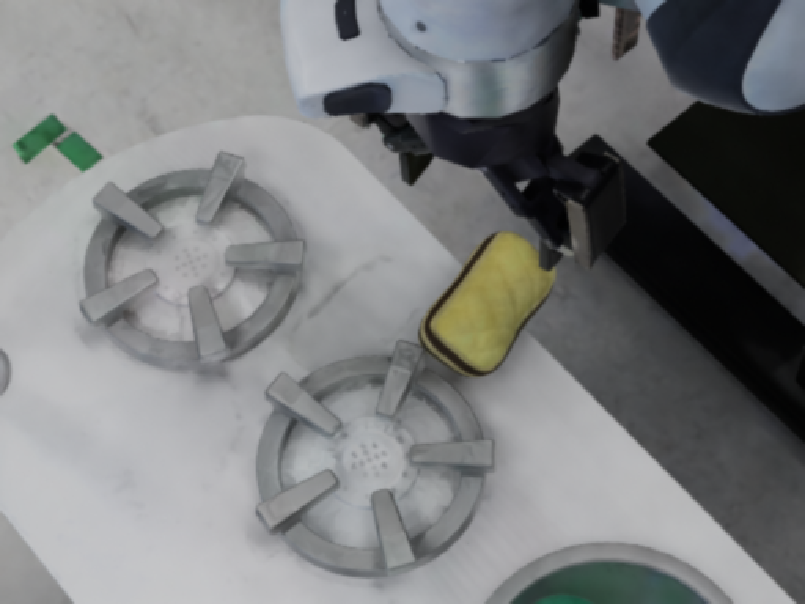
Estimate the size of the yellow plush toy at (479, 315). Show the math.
Physical size ≈ 8.6 cm
Edge pixels: (443, 364), (532, 247)
Size in pixels = √((532 - 443)² + (364 - 247)²) = 147 px
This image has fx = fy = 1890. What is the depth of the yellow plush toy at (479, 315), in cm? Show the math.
Depth = focal length × physical size / size in pixels = 1890 × 8.6 / 147 = 110.6 cm
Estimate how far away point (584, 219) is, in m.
0.896
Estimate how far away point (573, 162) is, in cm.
90.1
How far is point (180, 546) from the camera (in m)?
1.072
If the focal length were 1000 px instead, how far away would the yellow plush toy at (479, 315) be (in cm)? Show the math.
Depth = focal length × physical size / size in pixels = 1000 × 8.6 / 147 = 58.5 cm
